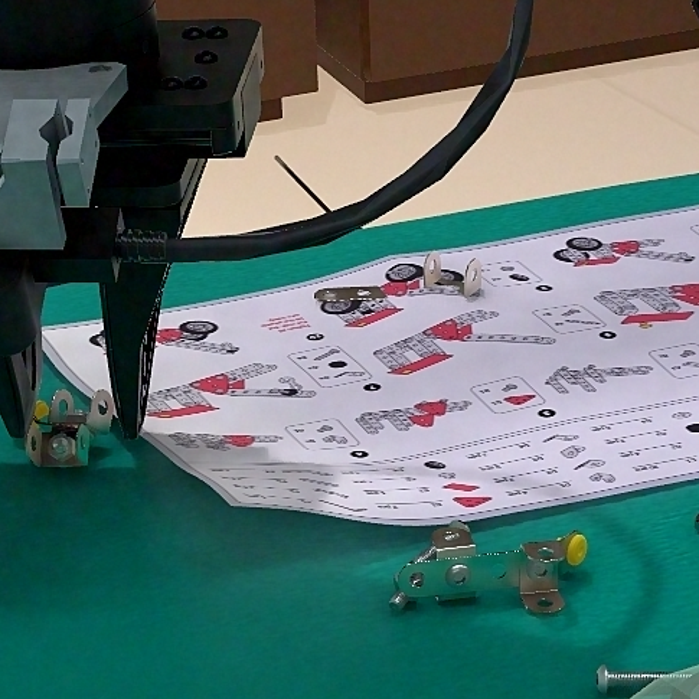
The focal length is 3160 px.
Along the camera's viewing axis, the silver sub assembly at <532, 575> is 76 cm out.
Of the surface at <443, 695> and the small bracket at <473, 286>, the camera is closer to the surface at <443, 695>.
Between the long silver bolt at <614, 676> and the metal bracket assembly at <67, 446>, the lens is nearest to the long silver bolt.
Taking depth into account, the metal bracket assembly at <67, 446> and the silver sub assembly at <532, 575> are 14 cm apart.
distance from the small bracket at <473, 286> to the long silver bolt at <614, 676> is roughly 23 cm
The surface at <309, 306> appears at a camera distance of 93 cm.
The surface at <107, 6> has a depth from the camera of 76 cm.
The surface at <309, 306> and the surface at <437, 652> are 21 cm apart.
